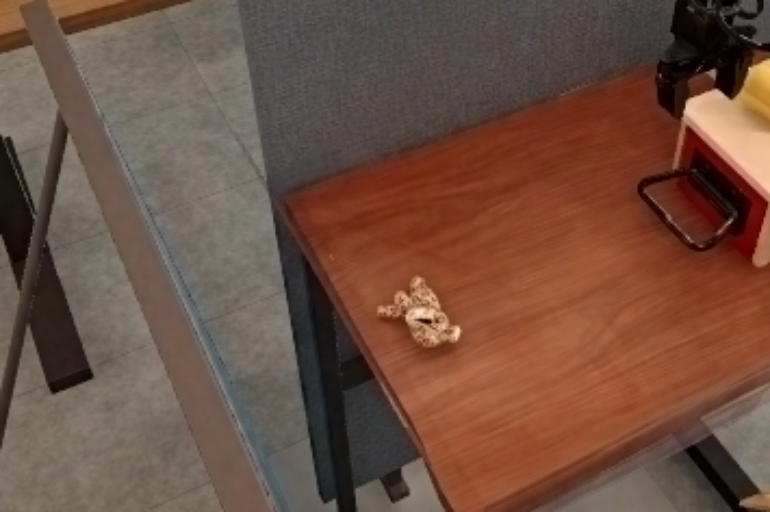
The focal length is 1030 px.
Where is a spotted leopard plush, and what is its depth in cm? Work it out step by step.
Location: (421, 302)
Endpoints: (397, 293), (438, 344)
Span in the image = √((438 − 397)² + (344 − 293)²) = 65 px
True span ≈ 6.0 cm
Depth = focal length × true span / span in the image = 1030 × 6.0 / 65 = 95.1 cm
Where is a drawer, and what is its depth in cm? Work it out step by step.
Location: (745, 211)
Endpoints: (672, 171), (754, 249)
Span in the image = √((754 − 672)² + (249 − 171)²) = 113 px
True span ≈ 10.8 cm
Depth = focal length × true span / span in the image = 1030 × 10.8 / 113 = 98.4 cm
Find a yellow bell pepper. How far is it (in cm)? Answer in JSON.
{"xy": [755, 94], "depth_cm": 96.2}
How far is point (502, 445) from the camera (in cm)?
83.4
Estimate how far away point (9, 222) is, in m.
1.807
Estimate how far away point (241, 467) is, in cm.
72.7
